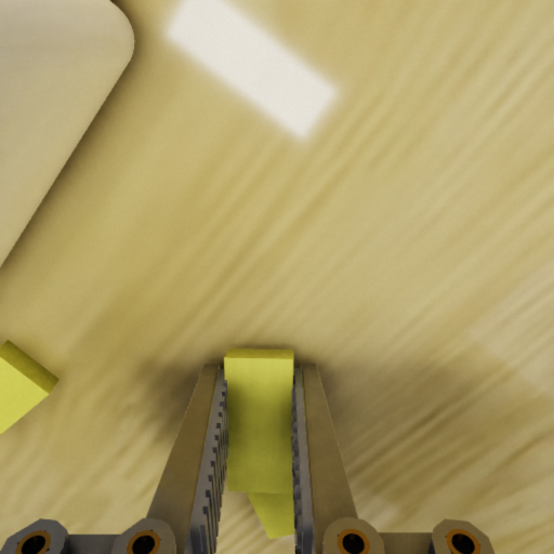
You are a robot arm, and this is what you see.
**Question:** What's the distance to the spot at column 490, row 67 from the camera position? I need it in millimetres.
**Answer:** About 108 millimetres.

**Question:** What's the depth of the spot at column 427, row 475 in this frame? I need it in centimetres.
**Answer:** Somewhere near 16.5 centimetres.

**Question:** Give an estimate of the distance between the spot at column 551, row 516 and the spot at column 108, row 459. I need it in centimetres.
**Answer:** It's about 16.5 centimetres.

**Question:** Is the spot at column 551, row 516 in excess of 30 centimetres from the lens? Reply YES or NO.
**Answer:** NO

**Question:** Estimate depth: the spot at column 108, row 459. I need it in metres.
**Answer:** Maybe 0.163 metres.

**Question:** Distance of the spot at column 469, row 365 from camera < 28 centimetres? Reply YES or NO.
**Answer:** YES

